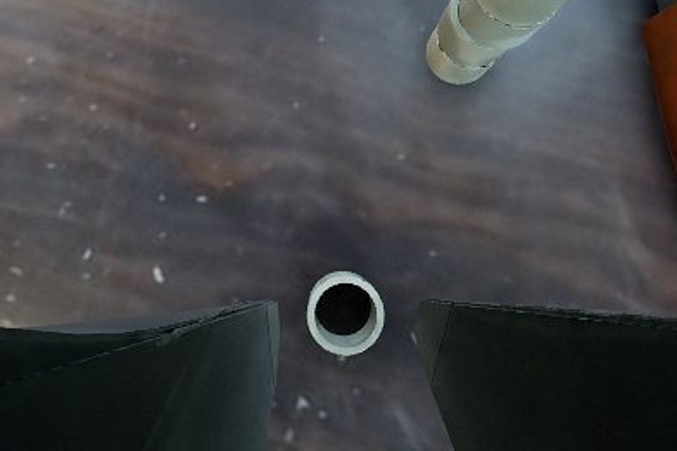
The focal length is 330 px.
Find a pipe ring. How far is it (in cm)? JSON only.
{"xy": [341, 341], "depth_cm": 9.4}
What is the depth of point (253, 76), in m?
0.109
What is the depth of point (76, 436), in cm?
1.6
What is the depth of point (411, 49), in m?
0.110
